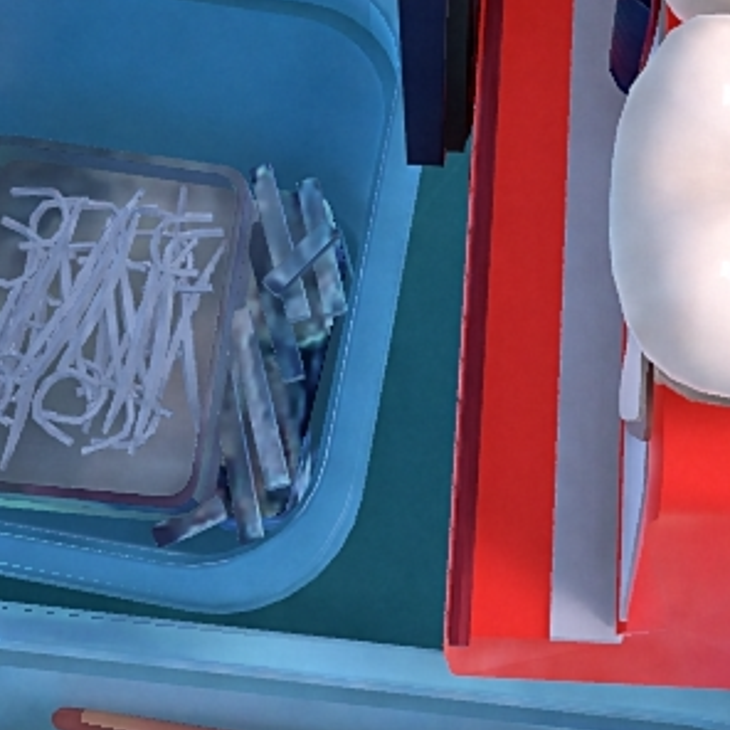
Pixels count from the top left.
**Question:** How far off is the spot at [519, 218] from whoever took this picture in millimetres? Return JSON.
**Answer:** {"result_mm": 128}

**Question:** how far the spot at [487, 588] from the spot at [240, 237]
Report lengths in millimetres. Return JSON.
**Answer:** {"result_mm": 289}

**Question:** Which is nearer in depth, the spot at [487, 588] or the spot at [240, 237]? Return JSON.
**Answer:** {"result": "spot at [487, 588]"}

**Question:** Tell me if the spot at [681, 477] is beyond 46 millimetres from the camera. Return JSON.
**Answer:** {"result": true}

